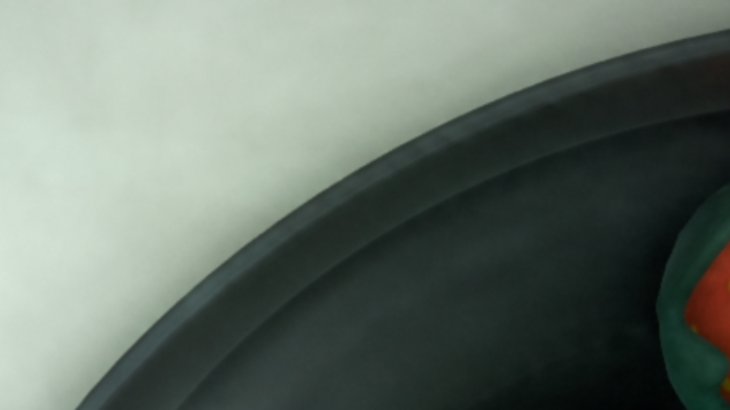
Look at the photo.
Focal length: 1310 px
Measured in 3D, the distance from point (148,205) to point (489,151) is 2.1 inches.
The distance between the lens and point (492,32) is 7.1 inches.
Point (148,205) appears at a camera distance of 7.2 inches.
